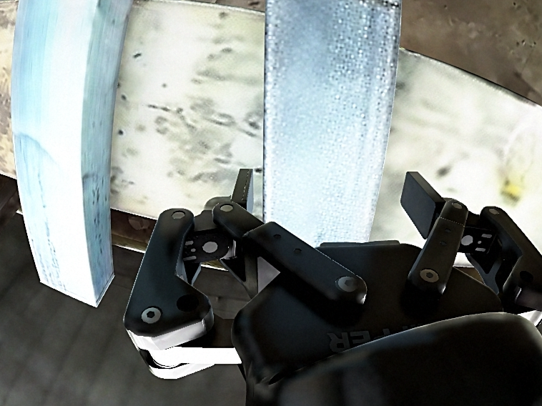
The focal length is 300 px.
Point (277, 110) vs. point (103, 76) — which is nearer the gripper?
point (277, 110)
